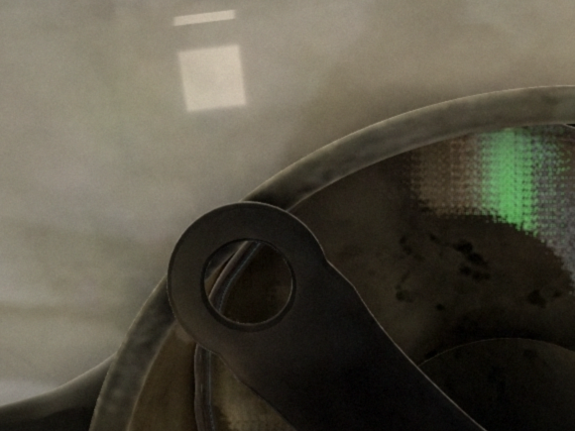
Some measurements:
Point (x=377, y=78) is how far from the camera?
=> About 19.0 cm.
How far is point (x=283, y=411) from me, looking through this camera?
=> About 13.7 cm.
What's the distance to point (x=255, y=216) from the camera position?
=> About 13.2 cm.
Measure how far point (x=283, y=411) and point (x=569, y=316) are from each other.
=> About 9.5 cm.
Depth of point (x=338, y=260) from the viewer?
=> About 20.0 cm.
From this vantage point, how far off is point (x=13, y=60)?
=> About 18.9 cm.
